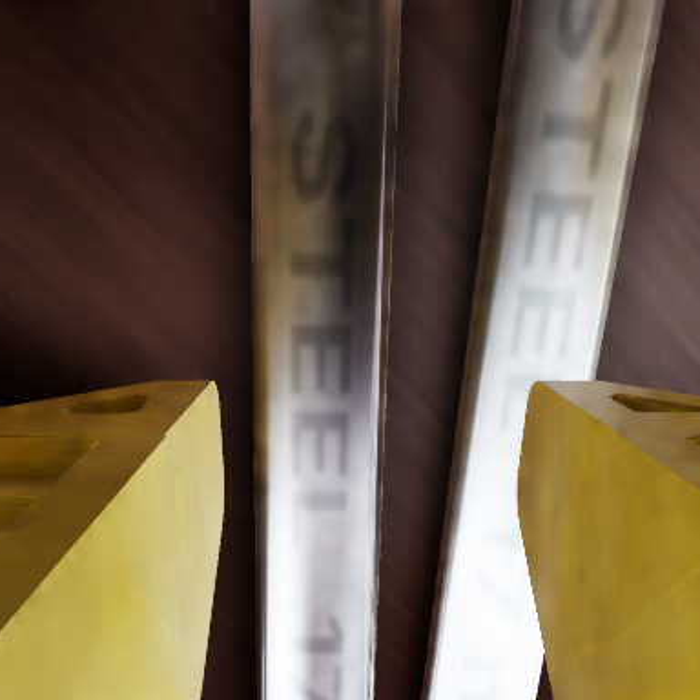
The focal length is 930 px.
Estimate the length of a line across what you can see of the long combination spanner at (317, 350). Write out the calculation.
Physical size ≈ 1.3 cm
Opposite edges: (253, 350), (388, 350)
Apparent size = 388 - 253 = 135 px
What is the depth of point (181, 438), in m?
0.07
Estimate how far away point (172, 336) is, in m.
0.10
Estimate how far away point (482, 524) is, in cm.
10.5
